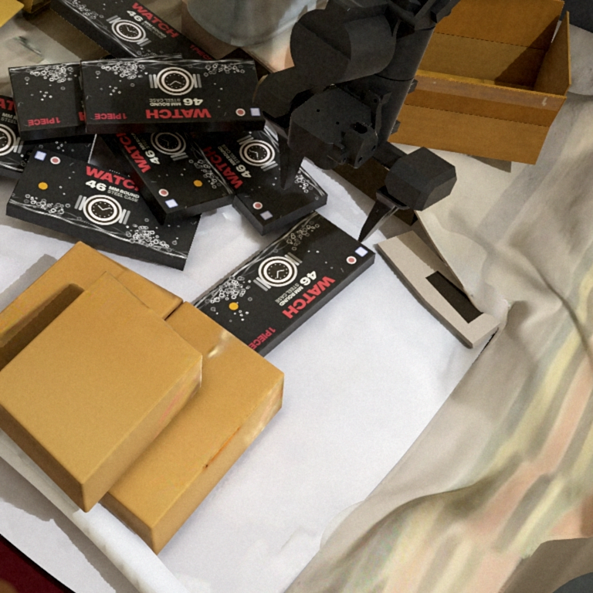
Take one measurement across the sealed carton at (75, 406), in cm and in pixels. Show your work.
Physical size ≈ 15.4 cm
Endpoints: (30, 457), (158, 315)
Size in the image = sqrt((158 - 30)^2 + (457 - 315)^2) = 191 px
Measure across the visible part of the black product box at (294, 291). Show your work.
Physical size ≈ 8.6 cm
Endpoints: (260, 251), (314, 314)
Size in the image = sqrt((314 - 260)^2 + (314 - 251)^2) = 83 px
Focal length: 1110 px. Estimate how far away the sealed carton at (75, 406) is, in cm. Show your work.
Distance = focal length * physical size / size in the image = 1110 * 15.4 / 191 = 89.5 cm
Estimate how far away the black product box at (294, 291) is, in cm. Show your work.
Distance = focal length * physical size / size in the image = 1110 * 8.6 / 83 = 115.0 cm
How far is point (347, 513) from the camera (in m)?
0.944
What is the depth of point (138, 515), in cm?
88.2
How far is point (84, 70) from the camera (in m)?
1.125
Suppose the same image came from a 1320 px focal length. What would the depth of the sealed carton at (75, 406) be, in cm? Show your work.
Distance = focal length * physical size / size in the image = 1320 * 15.4 / 191 = 106.4 cm
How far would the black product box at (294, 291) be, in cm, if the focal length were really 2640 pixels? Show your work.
Distance = focal length * physical size / size in the image = 2640 * 8.6 / 83 = 273.5 cm
